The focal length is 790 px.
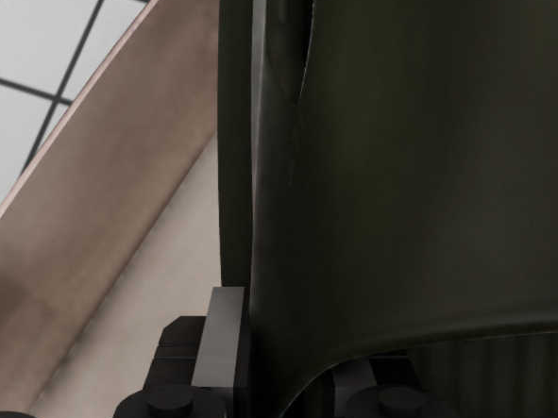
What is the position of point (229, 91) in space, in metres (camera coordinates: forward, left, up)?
(0.138, 0.009, 0.021)

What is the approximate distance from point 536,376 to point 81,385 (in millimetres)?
153

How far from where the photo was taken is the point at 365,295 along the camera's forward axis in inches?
3.58

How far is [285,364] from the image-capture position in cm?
9.8

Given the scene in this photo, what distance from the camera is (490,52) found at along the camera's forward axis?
93mm

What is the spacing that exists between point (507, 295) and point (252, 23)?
0.228 ft

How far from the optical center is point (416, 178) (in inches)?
3.64

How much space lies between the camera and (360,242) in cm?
9.4

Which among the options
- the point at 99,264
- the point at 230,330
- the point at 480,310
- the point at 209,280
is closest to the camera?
the point at 480,310

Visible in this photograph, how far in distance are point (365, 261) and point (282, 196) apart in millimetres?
19

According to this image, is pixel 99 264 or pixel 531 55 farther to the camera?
pixel 99 264

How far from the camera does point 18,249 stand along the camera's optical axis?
0.180 metres

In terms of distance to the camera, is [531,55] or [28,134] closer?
[531,55]

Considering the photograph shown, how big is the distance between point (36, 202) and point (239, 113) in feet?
0.212

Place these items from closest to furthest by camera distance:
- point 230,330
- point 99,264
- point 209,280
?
point 230,330
point 99,264
point 209,280

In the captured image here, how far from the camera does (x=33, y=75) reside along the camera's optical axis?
282mm

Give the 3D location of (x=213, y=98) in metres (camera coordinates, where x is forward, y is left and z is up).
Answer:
(0.253, 0.021, 0.036)

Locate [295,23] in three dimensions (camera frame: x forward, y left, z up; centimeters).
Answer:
(11.9, -0.3, 2.8)

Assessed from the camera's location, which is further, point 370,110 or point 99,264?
point 99,264

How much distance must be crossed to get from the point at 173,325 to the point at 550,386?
0.072 metres

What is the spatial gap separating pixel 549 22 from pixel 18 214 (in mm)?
121

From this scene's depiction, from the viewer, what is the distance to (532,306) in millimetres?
86

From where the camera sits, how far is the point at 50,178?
17.7cm
